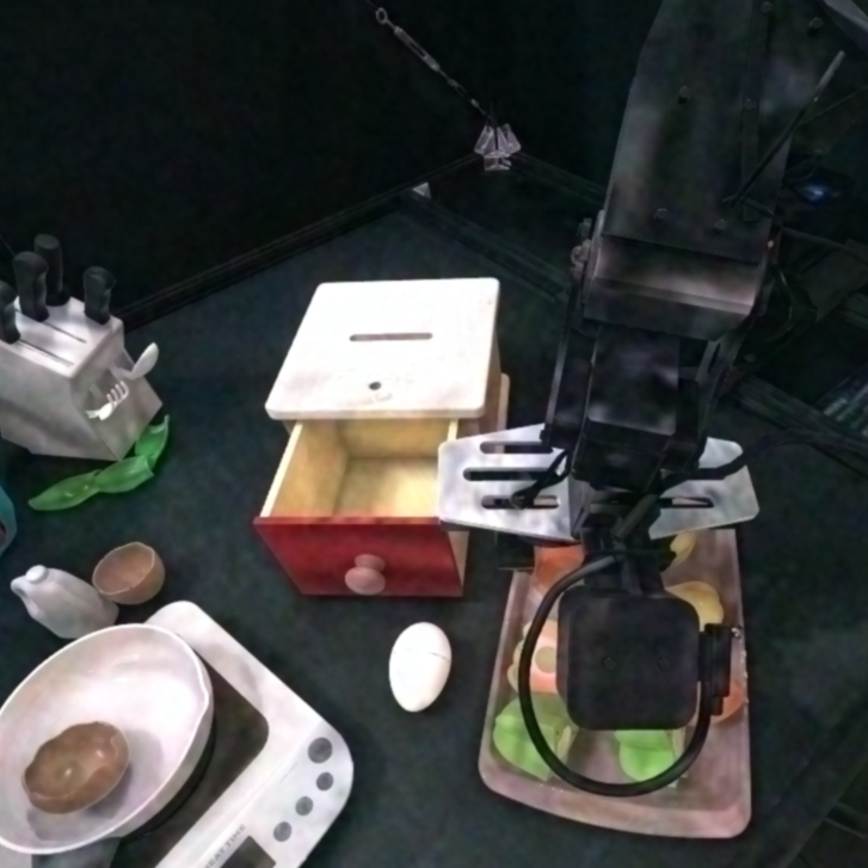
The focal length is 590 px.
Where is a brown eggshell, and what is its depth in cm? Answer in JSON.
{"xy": [133, 583], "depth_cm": 43.7}
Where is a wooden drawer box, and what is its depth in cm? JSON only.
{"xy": [354, 484], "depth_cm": 46.9}
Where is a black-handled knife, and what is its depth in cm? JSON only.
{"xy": [31, 264], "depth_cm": 40.7}
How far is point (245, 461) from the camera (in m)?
0.52
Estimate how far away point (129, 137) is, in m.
0.57
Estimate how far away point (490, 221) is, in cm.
74.6
